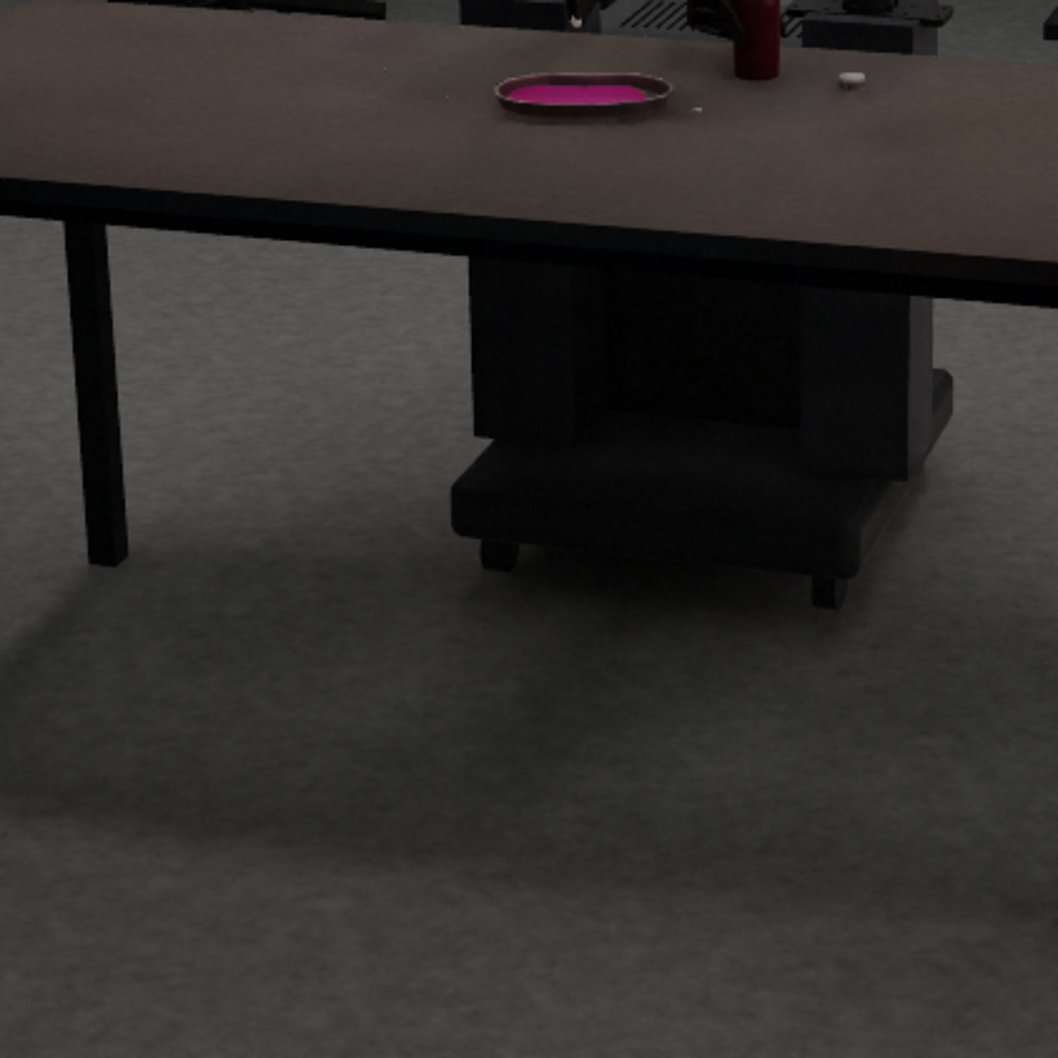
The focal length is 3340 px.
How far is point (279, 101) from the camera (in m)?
3.750
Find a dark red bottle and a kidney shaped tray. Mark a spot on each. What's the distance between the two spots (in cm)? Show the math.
Dark red bottle: pixel (763, 28), depth: about 378.9 cm
Kidney shaped tray: pixel (660, 99), depth: about 369.2 cm
Gap in the image plane: about 14.2 cm
Depth gap = 378.9 - 369.2 = 9.7 cm
Straight-line distance = sqrt(gap in the image plane^2 + depth gap^2) = sqrt(14.2^2 + 9.7^2) = 17.2 cm
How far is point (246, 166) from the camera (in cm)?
351.7
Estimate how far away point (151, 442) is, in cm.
476.1
